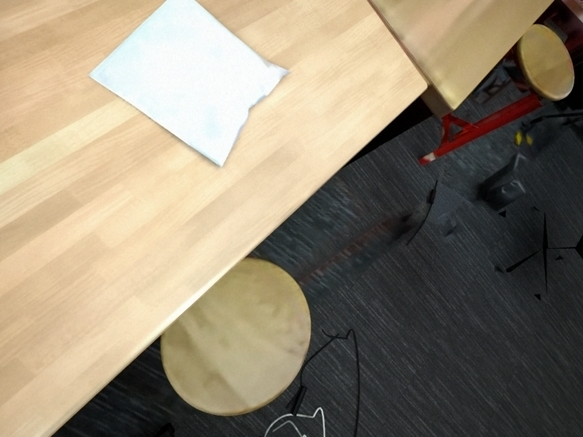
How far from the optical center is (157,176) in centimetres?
33.3

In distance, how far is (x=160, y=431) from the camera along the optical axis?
1111 millimetres

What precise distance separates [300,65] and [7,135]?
359 mm

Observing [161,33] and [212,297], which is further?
[212,297]

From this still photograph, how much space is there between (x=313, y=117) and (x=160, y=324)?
333 mm

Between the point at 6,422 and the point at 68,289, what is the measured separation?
0.404ft

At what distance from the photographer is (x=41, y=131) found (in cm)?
30.1

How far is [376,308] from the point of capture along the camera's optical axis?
60.76 inches

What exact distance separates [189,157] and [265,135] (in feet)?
0.341

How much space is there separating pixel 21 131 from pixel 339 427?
1.632 meters

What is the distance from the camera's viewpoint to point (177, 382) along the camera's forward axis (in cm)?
58.0

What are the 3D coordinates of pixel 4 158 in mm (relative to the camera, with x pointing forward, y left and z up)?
(287, 290, 61)

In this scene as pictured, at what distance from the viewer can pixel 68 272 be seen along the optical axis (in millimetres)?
292

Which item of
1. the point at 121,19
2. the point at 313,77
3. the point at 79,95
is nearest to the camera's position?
the point at 79,95

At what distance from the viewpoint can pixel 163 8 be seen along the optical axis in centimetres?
36.0

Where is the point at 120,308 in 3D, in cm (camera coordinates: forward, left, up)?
(30.3, 18.2, -9.6)

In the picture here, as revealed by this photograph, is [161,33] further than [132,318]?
Yes

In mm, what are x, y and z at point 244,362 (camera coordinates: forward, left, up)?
(630, 104, -319)

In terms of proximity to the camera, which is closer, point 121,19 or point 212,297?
point 121,19

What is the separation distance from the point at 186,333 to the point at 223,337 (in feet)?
0.256

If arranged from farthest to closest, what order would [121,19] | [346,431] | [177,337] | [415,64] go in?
1. [346,431]
2. [177,337]
3. [415,64]
4. [121,19]

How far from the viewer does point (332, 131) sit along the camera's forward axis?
1.385 feet

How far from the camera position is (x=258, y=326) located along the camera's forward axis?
65.1 cm
